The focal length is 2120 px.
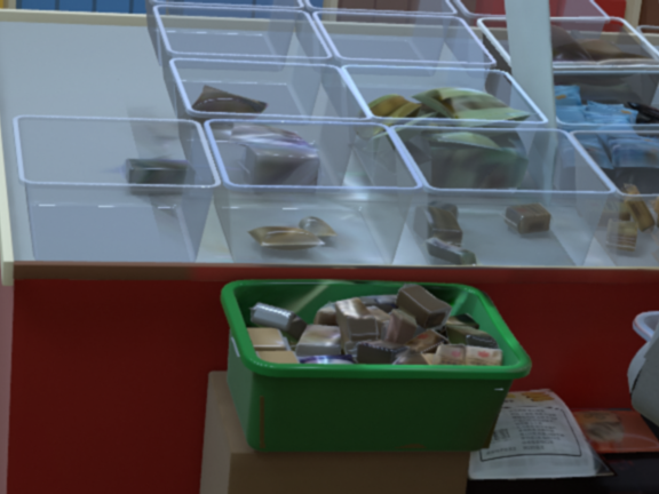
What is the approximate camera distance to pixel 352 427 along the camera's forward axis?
118.22 inches

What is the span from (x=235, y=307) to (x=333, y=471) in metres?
0.278

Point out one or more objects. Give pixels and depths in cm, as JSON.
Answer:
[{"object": "green plastic basket", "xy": [399, 419], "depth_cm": 300.9}, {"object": "clear bin", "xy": [477, 207], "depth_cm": 322.1}]

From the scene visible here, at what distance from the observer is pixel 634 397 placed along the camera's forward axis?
2.751 metres

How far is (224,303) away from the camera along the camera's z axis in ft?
10.172

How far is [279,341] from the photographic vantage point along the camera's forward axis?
120.49 inches

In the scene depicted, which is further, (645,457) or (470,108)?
(470,108)

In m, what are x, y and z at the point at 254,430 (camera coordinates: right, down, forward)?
(-0.106, 0.259, 2.991)

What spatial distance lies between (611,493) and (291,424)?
20.05 inches

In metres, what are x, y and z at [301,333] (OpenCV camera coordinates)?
(-0.041, 0.127, 3.121)

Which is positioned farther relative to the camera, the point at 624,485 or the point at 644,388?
the point at 624,485

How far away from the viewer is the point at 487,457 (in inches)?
122.43

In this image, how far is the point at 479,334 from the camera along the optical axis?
3.101 m

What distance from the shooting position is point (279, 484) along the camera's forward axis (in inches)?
119.72

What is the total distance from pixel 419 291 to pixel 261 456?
36.5 cm

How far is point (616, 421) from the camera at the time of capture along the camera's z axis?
10.812 feet

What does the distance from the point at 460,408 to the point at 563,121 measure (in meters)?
0.827

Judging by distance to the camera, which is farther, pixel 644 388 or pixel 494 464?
pixel 494 464
